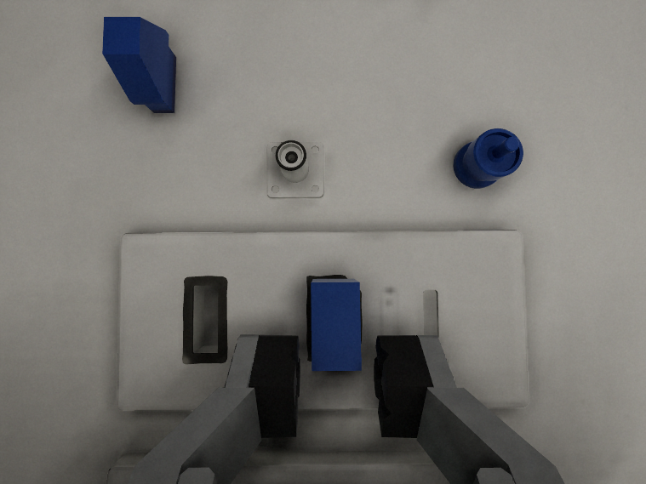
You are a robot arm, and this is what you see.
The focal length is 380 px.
Estimate how far the blue stepped cylinder near [483, 161] lies from the point at [128, 26] in the physical scene. Report lengths in inches. No need to be exact. The distance is about 4 inches.
Tell me the distance between the point at [0, 434] and the point at [42, 196]. Report lengths in inches. No need to be exact. approx 3 inches
Estimate depth: the blue stepped cylinder near [483, 161]. Report lengths in inches. No need to be exact. It's roughly 4 inches from the lens.
How far is the point at [530, 291] from me, looking through this camera? Report lengths in inches. No need to be exact. That's 5 inches.
What's the as-the-crow-flies distance from the point at [530, 291] to the point at [106, 285]? Report lengths in inches. No need to be exact. Straight line: 5 inches.
